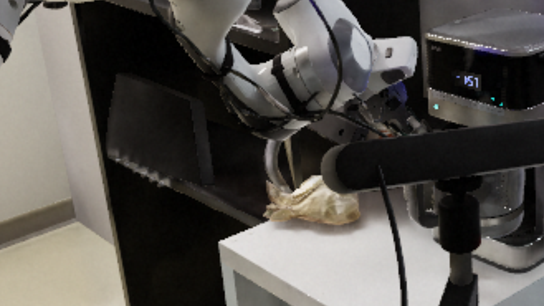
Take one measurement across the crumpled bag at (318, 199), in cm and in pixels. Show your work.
Physical size ≈ 15.7 cm
Edges: (269, 197), (358, 201)
Size in pixels = √((358 - 269)² + (201 - 197)²) = 89 px
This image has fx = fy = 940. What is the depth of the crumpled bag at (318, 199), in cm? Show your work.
Distance from the camera = focal length · physical size / size in pixels = 940 · 15.7 / 89 = 165.8 cm
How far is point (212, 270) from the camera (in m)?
2.779
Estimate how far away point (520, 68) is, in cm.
134.2
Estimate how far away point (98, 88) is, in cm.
239.9
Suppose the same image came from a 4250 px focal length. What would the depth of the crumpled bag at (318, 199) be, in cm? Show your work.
Distance from the camera = focal length · physical size / size in pixels = 4250 · 15.7 / 89 = 749.7 cm
